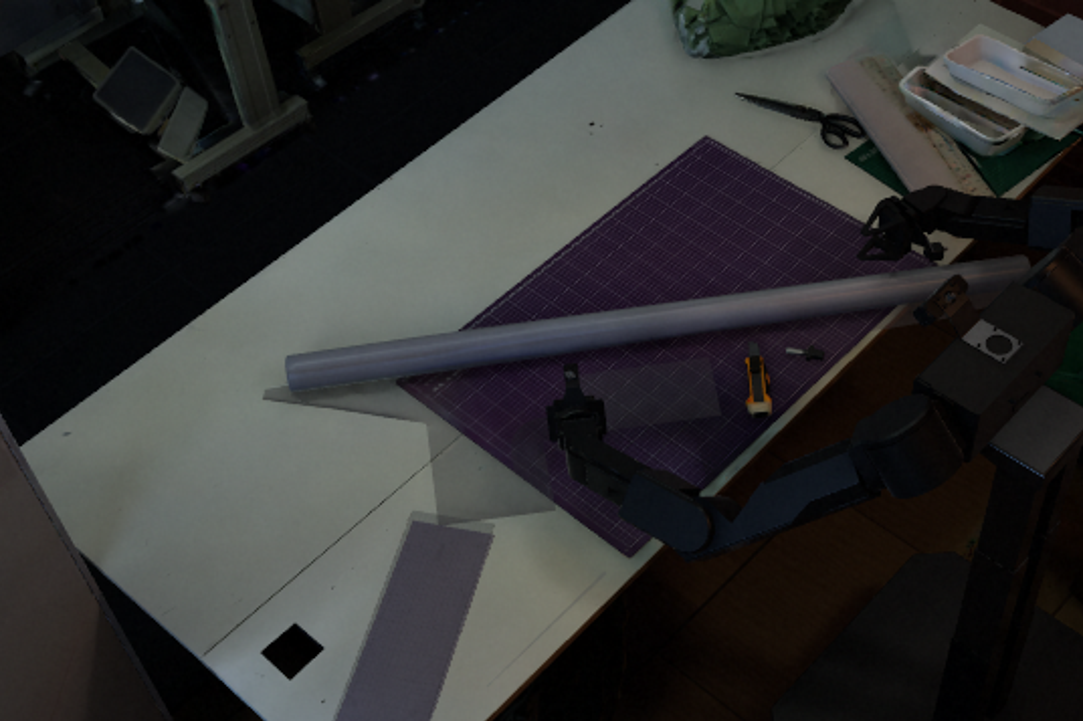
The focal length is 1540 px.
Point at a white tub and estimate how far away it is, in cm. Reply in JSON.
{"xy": [1051, 91], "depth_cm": 318.5}
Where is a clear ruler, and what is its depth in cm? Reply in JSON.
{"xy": [431, 586], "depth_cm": 259.6}
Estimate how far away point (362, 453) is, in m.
2.796
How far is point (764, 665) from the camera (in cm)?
340.2
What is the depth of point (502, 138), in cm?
333.3
